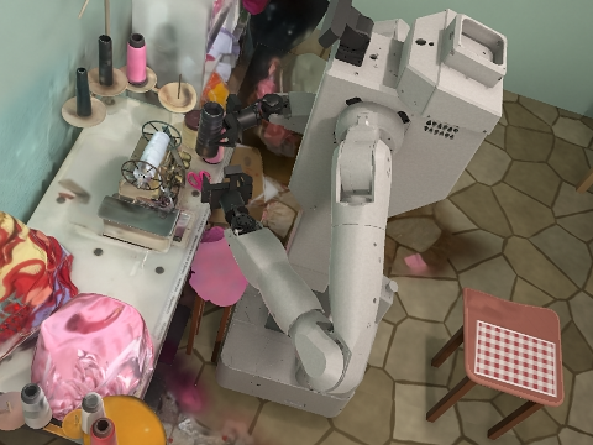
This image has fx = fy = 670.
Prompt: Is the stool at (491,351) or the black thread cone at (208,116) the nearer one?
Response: The black thread cone.

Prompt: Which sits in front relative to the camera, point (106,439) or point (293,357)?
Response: Point (106,439).

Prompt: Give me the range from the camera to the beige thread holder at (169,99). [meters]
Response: 2.13 m.

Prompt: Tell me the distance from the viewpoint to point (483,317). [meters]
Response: 2.41 m.

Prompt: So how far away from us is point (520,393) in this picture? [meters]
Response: 2.26 m.

